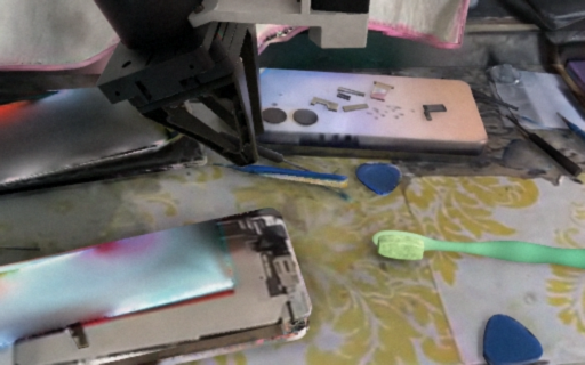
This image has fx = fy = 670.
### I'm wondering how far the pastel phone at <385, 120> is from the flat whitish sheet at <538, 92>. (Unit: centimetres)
14.7

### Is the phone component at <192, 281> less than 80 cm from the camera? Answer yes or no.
Yes

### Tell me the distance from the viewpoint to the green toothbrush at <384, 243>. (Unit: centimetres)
38.6

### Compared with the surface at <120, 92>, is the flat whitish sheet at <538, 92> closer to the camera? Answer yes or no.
No

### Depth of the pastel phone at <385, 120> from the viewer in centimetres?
46.9

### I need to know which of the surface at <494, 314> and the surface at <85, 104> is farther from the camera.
surface at <85, 104>

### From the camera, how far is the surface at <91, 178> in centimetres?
41.9

